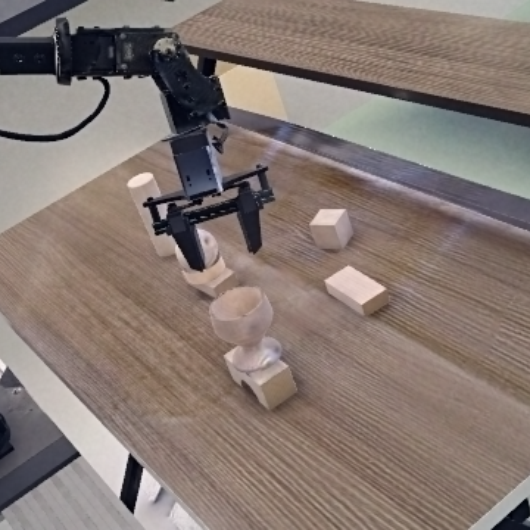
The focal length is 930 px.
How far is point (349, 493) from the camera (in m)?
0.666
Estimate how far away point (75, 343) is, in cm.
94.2
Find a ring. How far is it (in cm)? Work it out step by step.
Location: (195, 276)
Opposite edges: (187, 278), (223, 262)
Span in the image = √((223 − 187)² + (278 − 262)²) = 39 px
True span ≈ 4.0 cm
Depth = focal length × true span / span in the image = 930 × 4.0 / 39 = 95.4 cm
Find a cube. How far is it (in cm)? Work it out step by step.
Location: (334, 223)
Opposite edges: (331, 209), (331, 248)
Span in the image = 248 − 209 = 39 px
True span ≈ 4.0 cm
Depth = focal length × true span / span in the image = 930 × 4.0 / 39 = 95.4 cm
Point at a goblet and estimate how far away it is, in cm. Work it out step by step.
Location: (240, 308)
Opposite edges: (232, 288), (260, 371)
Span in the image = √((260 − 232)² + (371 − 288)²) = 88 px
True span ≈ 7.3 cm
Depth = focal length × true span / span in the image = 930 × 7.3 / 88 = 77.1 cm
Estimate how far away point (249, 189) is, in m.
0.732
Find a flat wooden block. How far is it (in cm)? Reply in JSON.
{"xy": [354, 287], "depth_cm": 84.4}
